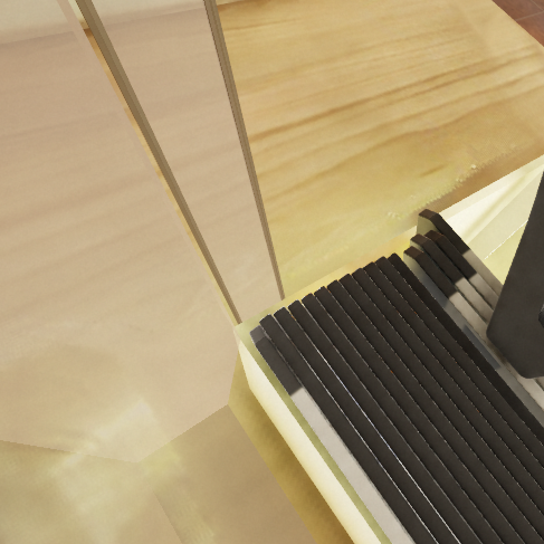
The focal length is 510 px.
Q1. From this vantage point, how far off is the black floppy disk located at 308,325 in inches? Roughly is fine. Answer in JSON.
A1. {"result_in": 4}

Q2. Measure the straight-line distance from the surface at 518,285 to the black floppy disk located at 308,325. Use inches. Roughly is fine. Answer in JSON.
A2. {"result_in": 2}

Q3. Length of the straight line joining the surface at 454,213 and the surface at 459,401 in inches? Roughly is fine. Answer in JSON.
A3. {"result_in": 3}

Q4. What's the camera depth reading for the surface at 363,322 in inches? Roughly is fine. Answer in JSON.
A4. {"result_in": 5}

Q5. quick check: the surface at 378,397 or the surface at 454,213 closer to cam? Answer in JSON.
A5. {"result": "surface at 378,397"}

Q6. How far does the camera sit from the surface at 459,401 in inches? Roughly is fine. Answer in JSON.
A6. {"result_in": 4}

